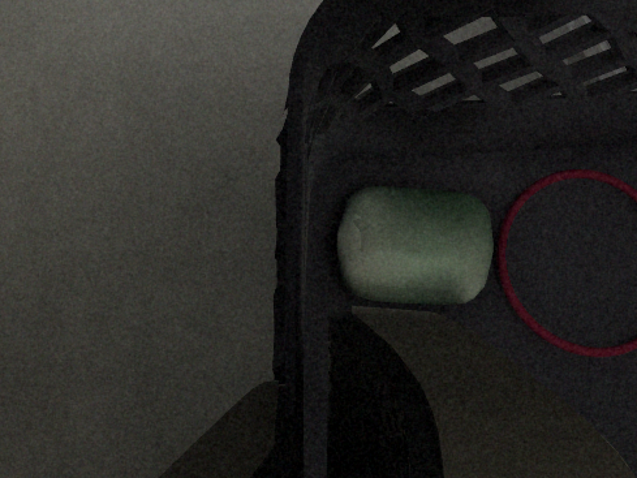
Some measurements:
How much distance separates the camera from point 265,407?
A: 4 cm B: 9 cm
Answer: B: 9 cm
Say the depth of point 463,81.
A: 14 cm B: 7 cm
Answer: A: 14 cm
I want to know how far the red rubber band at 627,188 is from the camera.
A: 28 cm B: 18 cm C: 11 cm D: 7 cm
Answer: B: 18 cm
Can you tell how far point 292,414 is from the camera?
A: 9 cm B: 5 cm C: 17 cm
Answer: A: 9 cm
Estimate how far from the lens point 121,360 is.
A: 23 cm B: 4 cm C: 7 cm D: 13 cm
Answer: A: 23 cm
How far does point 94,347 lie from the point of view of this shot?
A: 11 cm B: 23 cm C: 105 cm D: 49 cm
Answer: B: 23 cm
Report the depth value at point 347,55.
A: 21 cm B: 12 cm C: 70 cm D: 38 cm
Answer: B: 12 cm
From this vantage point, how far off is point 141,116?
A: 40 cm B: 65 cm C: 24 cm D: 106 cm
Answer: C: 24 cm
